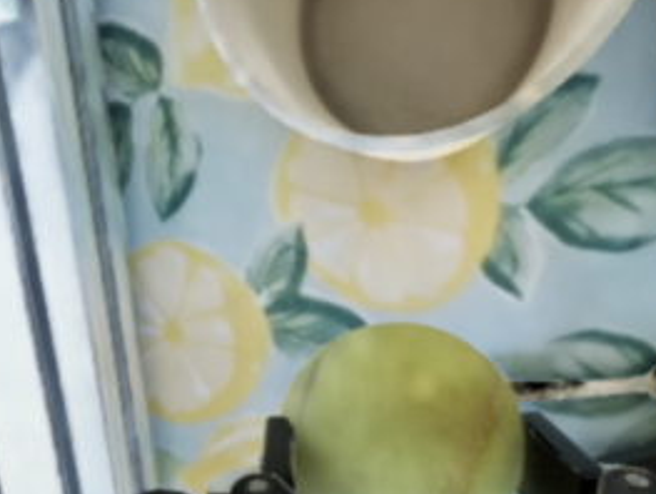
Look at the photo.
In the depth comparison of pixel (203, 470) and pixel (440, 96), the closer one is pixel (440, 96).
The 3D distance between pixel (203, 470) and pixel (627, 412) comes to 170 millimetres.
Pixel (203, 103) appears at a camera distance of 230 millimetres.
